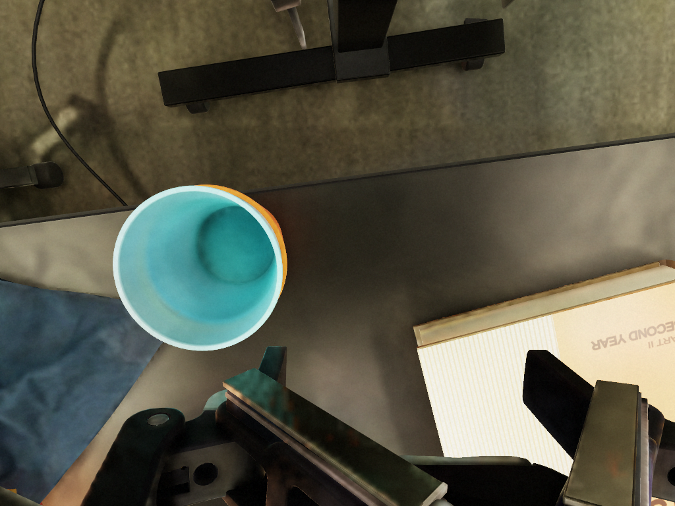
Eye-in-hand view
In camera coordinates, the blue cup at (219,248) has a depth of 0.27 m.
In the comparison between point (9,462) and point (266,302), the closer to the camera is point (266,302).
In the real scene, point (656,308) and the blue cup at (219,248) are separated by 0.28 m, point to point.
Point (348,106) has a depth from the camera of 0.98 m.
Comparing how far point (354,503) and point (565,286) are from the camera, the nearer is point (354,503).
